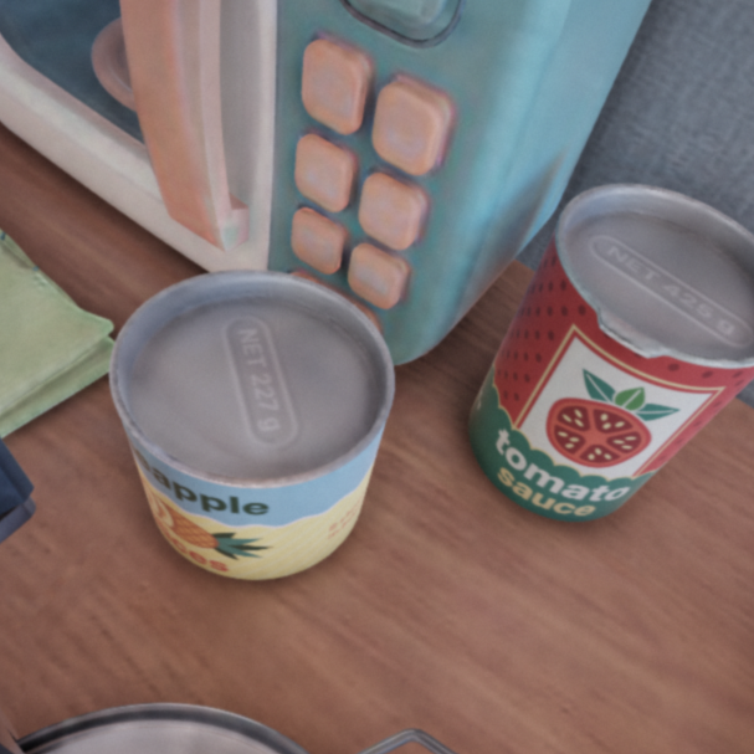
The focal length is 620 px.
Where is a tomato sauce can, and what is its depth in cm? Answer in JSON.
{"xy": [569, 414], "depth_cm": 16.6}
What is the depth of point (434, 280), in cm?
17.5
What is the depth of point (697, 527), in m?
0.217
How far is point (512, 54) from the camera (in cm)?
12.5
